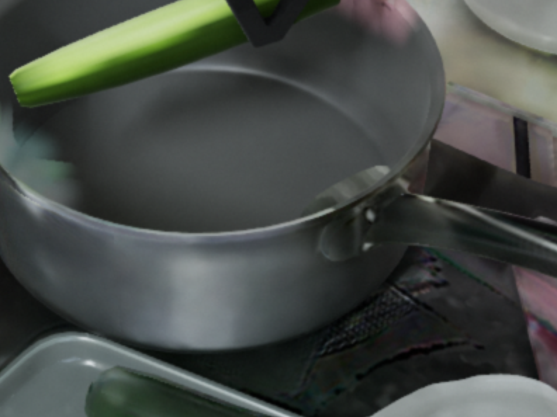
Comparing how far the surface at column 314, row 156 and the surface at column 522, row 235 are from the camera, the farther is the surface at column 314, row 156.
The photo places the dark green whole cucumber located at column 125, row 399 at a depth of 0.471 m.
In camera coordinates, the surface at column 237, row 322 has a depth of 0.504 m.
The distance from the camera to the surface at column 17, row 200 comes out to 0.490 m.
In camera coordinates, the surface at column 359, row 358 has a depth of 0.532 m.
